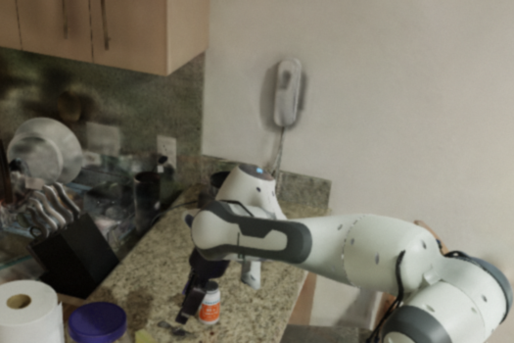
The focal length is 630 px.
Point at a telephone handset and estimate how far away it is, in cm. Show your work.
Position in the image: (287, 87)
Edges: (281, 126), (288, 59)
Size in pixels = √((288 − 281)² + (126 − 59)²) = 67 px
Actual size ≈ 21.0 cm
Depth = focal length × actual size / size in pixels = 630 × 21.0 / 67 = 197.5 cm
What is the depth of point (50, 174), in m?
2.093
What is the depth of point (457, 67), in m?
1.840
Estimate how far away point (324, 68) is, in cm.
192.9
